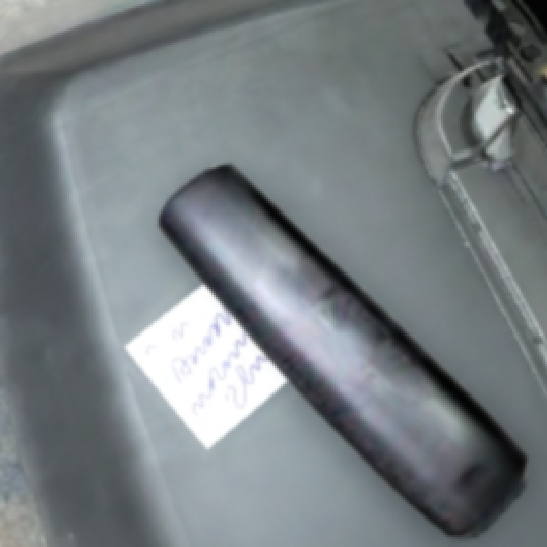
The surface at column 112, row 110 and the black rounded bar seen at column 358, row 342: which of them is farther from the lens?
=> The surface at column 112, row 110.
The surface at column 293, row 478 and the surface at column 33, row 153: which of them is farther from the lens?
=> The surface at column 33, row 153.
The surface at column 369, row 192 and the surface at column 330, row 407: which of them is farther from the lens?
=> The surface at column 369, row 192.
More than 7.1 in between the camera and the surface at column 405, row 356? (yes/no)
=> Yes.
